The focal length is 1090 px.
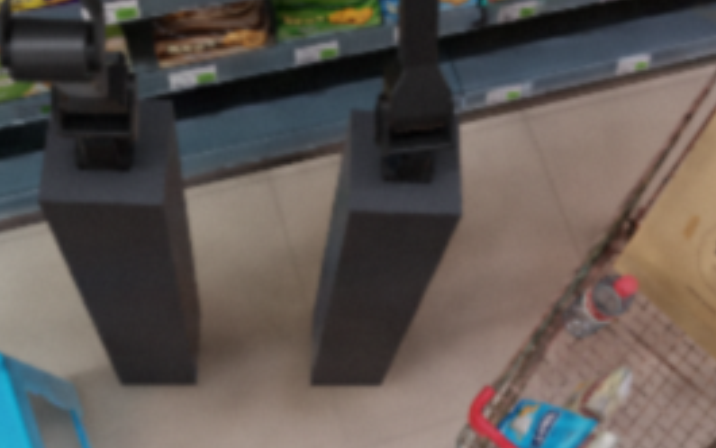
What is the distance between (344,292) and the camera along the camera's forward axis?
1.656 metres

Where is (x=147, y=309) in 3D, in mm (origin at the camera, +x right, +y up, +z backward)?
(-317, -128, -1724)

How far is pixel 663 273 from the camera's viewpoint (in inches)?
69.15

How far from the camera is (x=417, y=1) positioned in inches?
46.04

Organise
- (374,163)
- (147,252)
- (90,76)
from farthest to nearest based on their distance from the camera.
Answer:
(147,252) → (374,163) → (90,76)

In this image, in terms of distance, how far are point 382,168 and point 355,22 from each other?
711mm

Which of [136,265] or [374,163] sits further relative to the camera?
[136,265]

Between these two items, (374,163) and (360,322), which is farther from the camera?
(360,322)

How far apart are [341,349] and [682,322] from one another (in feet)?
1.954

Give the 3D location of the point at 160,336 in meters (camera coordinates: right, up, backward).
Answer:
(-0.321, -0.183, -1.867)

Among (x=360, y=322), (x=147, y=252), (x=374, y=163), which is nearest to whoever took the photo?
(x=374, y=163)

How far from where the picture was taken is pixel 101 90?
114.4cm

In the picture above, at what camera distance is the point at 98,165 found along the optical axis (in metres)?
1.322

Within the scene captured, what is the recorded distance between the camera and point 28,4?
1661 mm

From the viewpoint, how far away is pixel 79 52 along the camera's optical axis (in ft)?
3.150

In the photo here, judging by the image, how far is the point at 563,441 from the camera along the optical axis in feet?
5.323

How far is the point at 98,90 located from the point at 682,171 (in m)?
0.951

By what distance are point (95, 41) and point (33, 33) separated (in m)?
0.050

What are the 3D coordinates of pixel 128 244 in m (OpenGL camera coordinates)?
(-0.293, -0.025, -1.457)

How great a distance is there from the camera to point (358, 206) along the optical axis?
1351 millimetres

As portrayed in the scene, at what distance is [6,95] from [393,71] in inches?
35.08

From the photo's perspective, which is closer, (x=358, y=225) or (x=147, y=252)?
(x=358, y=225)

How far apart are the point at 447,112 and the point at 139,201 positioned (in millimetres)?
380
